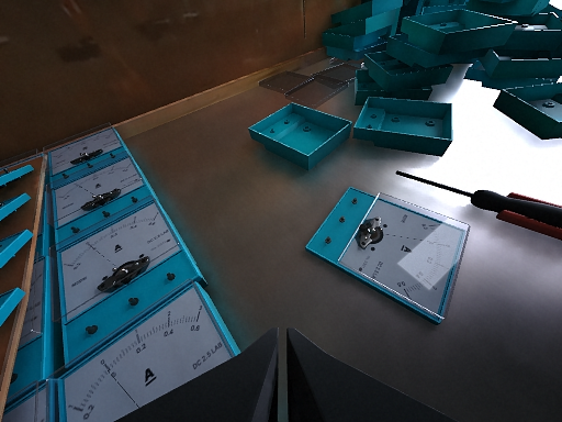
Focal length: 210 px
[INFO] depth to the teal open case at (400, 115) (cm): 33.5
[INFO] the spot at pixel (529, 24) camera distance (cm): 37.8
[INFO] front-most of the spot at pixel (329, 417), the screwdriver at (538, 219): spot at pixel (329, 417)
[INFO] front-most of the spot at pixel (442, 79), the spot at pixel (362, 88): spot at pixel (442, 79)
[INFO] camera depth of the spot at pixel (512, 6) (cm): 35.1
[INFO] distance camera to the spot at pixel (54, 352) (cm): 15.0
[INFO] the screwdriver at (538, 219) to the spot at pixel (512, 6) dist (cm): 41.2
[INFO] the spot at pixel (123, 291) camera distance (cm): 16.7
